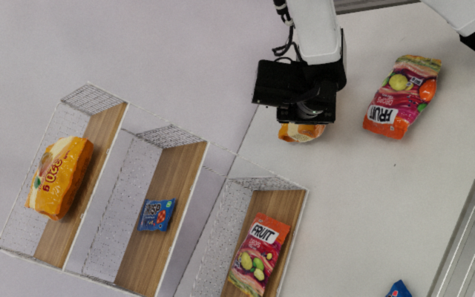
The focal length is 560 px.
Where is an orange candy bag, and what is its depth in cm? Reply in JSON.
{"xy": [62, 168], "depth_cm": 91.0}
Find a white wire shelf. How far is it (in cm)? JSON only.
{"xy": [182, 219], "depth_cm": 98.5}
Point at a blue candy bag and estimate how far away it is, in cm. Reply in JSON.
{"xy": [162, 213], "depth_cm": 101.9}
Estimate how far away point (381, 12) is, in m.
1.18
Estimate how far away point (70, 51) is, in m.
1.27
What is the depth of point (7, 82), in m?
1.22
